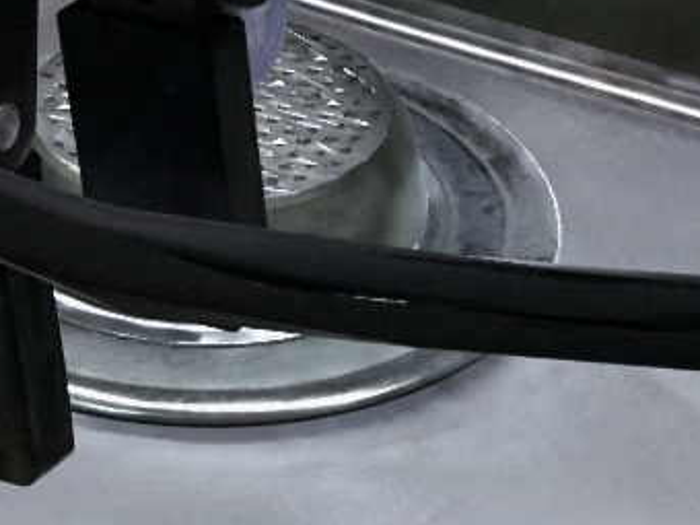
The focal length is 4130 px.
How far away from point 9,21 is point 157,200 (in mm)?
55

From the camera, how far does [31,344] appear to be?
441 millimetres

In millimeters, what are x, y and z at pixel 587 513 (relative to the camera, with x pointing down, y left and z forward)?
(37, -35, 608)

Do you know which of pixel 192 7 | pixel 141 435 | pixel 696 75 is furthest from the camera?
pixel 696 75

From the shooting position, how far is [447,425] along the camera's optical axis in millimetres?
624

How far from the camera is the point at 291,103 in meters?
0.652

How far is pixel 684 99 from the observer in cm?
69.5

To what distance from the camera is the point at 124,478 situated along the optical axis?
0.608 m

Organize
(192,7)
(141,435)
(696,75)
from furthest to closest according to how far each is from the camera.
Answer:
(696,75)
(141,435)
(192,7)

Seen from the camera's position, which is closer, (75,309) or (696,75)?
(75,309)

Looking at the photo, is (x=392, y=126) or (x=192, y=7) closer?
(x=192, y=7)

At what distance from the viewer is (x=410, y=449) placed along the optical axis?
61.8cm

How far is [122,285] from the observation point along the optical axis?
0.294 meters

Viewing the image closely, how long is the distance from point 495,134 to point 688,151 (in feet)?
0.106

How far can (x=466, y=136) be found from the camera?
68.4 cm

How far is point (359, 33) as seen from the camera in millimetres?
716

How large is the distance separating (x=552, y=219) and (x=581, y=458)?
58 millimetres

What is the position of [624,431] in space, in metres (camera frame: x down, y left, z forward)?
(0.026, -0.042, 0.626)

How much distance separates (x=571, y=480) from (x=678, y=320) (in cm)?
29.5

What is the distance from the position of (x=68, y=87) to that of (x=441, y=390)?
0.169 meters

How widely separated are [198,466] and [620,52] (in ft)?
0.424

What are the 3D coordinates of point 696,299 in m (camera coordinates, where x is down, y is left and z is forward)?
(0.003, -0.027, 0.321)
